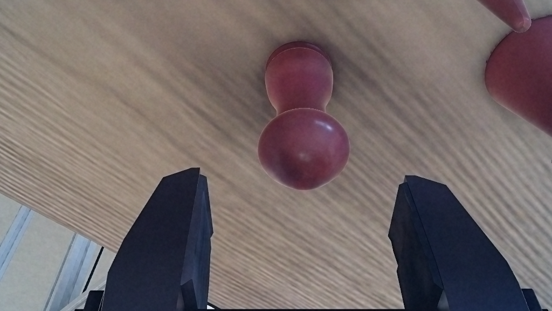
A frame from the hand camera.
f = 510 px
How far are the fingers' ends from the surface at (158, 42), in mm? Answer in JSON.
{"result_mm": 85}

Is the surface at (399, 76) less than 100 millimeters from where the fingers end? Answer in JSON.
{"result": true}

You're trying to reach the surface at (136, 163). Move left or right? Answer in JSON.
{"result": "left"}

